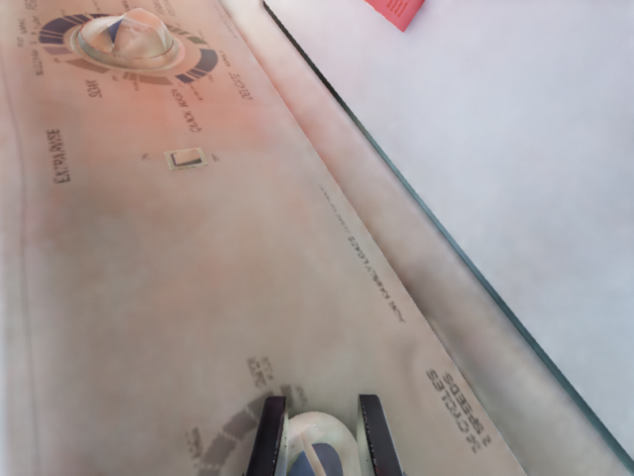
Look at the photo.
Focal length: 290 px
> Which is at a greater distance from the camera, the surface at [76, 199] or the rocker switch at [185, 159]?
rocker switch at [185, 159]
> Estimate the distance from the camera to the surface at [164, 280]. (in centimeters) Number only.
13.0
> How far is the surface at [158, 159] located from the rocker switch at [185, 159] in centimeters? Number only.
1.4
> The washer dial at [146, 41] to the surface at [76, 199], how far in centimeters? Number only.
12.8
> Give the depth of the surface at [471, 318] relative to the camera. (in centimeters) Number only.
15.4
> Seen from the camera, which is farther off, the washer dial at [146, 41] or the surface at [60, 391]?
washer dial at [146, 41]
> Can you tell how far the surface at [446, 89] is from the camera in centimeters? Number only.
15.6
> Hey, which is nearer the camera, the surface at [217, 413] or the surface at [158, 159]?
surface at [217, 413]
